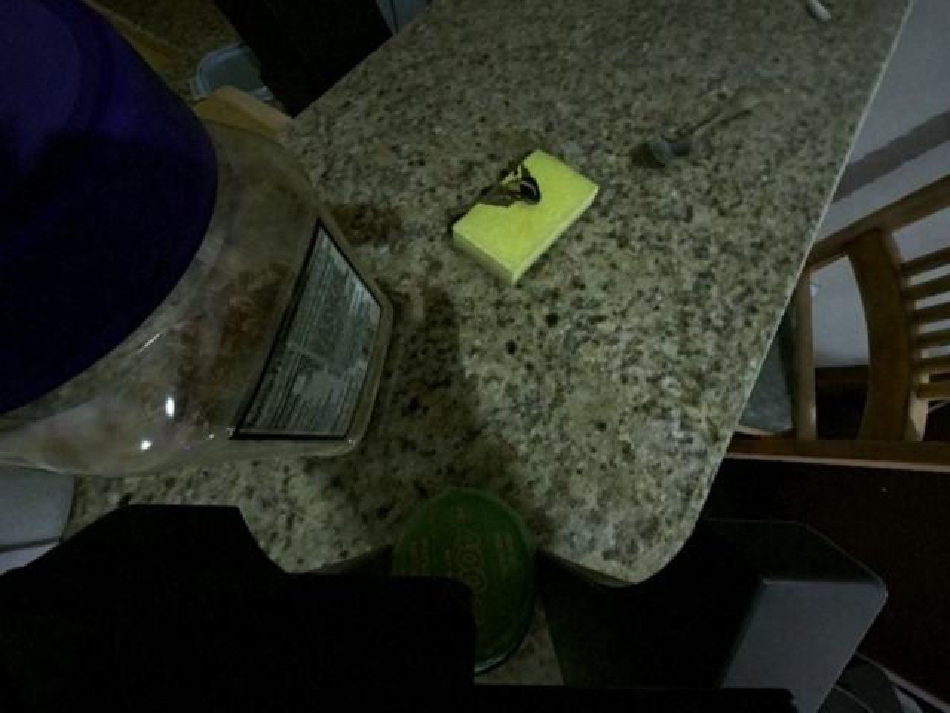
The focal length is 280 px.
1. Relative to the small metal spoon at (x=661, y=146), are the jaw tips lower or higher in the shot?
Lower
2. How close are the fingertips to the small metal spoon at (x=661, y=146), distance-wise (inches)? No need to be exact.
15 in
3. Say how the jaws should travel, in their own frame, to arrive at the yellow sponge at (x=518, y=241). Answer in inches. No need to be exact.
Right by 2 in / up by 6 in / forward by 5 in
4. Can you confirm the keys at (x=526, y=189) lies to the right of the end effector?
Yep
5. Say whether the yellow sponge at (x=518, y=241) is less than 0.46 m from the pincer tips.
Yep
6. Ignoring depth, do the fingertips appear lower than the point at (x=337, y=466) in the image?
Yep
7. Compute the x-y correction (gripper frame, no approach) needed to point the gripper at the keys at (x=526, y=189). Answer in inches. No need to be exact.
Right by 2 in / up by 8 in
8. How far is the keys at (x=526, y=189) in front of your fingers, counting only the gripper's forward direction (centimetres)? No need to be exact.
16 cm
